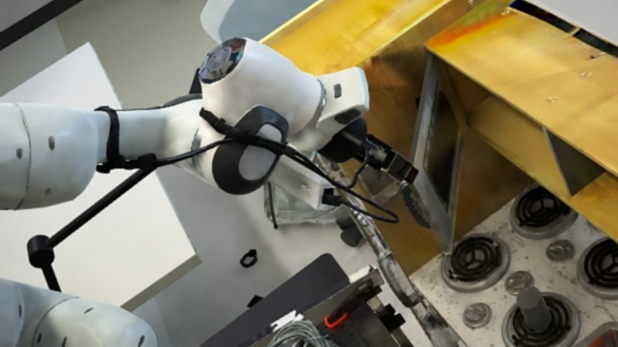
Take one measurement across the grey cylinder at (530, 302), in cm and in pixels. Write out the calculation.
True size ≈ 7.3 cm
Edges: (524, 288), (543, 328)
Size in the image = √((543 - 524)² + (328 - 288)²) = 44 px
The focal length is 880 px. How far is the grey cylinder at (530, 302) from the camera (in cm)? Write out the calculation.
Distance from the camera = focal length · true size / size in the image = 880 · 7.3 / 44 = 146.0 cm
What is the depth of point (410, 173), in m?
1.22
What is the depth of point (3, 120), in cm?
85.1
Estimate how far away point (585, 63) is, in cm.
127.0
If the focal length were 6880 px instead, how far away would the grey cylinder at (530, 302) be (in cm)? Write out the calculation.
Distance from the camera = focal length · true size / size in the image = 6880 · 7.3 / 44 = 1141.5 cm
